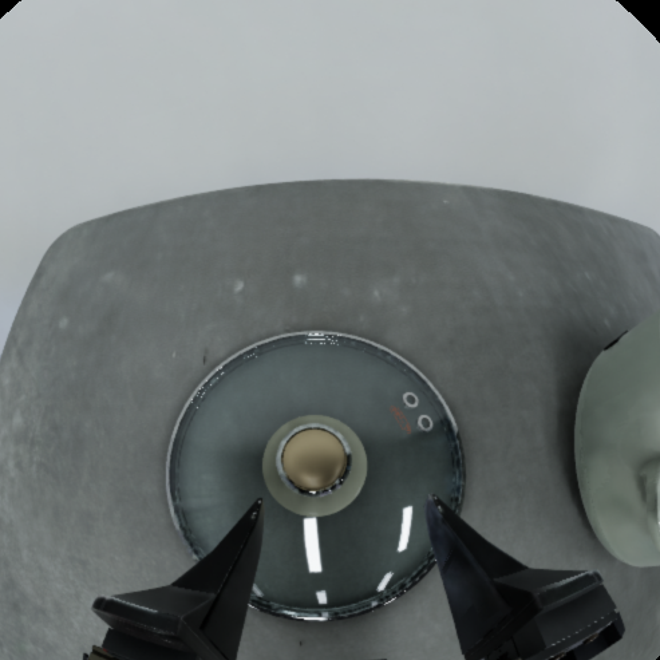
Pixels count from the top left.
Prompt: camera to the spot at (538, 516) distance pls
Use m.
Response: ~0.200 m

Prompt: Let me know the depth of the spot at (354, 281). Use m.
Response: ~0.323 m

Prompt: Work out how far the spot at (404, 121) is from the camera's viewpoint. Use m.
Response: ~0.357 m

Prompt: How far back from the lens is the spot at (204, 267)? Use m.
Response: ~0.332 m

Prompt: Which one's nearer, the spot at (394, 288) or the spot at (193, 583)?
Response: The spot at (193, 583)

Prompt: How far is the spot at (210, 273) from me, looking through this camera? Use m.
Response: ~0.327 m

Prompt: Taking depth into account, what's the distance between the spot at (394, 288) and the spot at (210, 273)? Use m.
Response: ~0.197 m

